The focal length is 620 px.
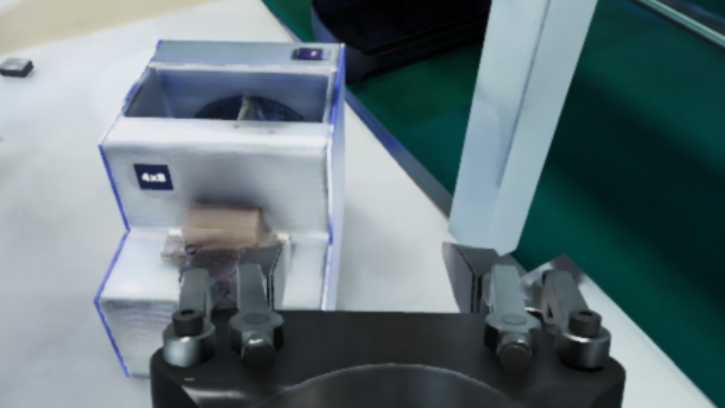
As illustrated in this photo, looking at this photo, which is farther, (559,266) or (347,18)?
(347,18)

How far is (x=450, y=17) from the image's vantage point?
716mm

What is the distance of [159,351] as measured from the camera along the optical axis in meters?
0.121

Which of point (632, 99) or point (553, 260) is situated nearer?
point (553, 260)

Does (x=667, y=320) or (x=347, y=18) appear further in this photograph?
(x=347, y=18)

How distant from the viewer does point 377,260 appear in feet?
1.504

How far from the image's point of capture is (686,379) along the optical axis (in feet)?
1.303

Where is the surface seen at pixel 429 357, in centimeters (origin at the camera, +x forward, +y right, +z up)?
(12.3, 1.3, -3.0)

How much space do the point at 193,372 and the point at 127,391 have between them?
30.7 centimetres

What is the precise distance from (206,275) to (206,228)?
189 mm

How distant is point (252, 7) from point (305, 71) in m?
0.364

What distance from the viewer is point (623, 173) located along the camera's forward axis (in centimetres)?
54.8

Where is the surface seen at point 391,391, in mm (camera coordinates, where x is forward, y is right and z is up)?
(85, 4, -26)

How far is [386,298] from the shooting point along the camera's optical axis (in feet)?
1.428

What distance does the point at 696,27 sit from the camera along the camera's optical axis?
0.691 m

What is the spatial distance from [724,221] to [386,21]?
1.304ft

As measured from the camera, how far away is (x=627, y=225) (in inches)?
19.95
